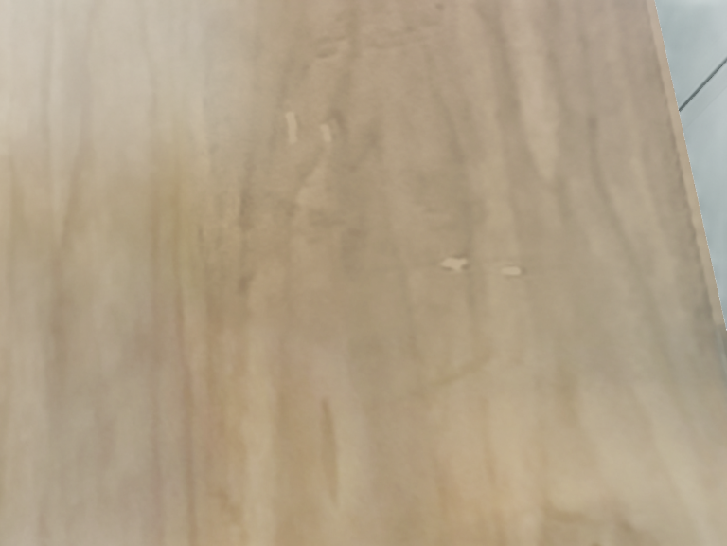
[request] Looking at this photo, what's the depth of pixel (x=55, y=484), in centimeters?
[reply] 26.9 centimeters
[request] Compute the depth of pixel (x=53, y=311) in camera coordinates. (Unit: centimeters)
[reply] 28.8 centimeters
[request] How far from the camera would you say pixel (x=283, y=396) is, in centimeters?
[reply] 27.9 centimeters
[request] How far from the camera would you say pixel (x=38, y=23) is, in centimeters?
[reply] 32.5 centimeters
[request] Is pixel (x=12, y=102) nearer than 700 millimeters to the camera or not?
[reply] Yes
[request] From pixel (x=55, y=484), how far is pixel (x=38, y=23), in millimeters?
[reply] 213 millimeters
